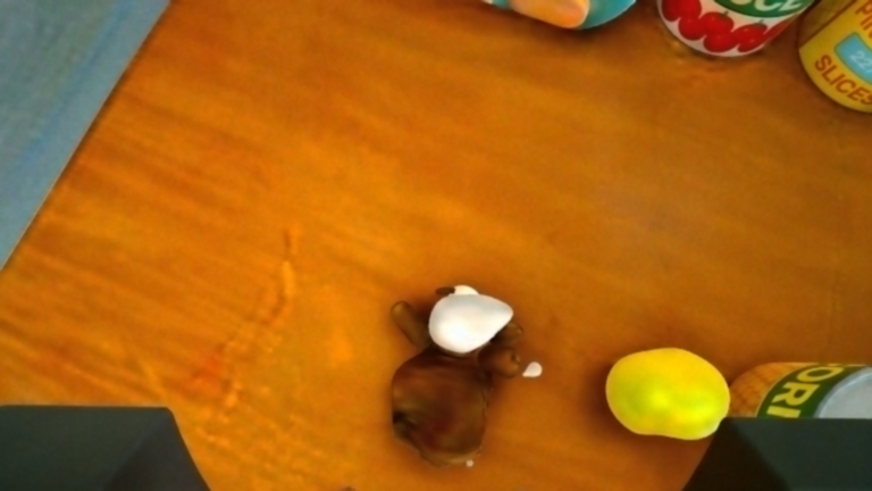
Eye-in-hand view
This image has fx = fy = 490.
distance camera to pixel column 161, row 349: 21.5 centimeters.
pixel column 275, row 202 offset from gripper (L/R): Left by 7.5 centimeters.
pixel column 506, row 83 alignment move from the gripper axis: Right by 3.5 centimeters and up by 11.0 centimeters.
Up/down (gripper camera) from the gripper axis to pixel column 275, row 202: Up.
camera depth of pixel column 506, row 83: 24.3 centimeters.
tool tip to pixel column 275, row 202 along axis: 11.2 centimeters.
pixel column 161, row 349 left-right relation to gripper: Left.
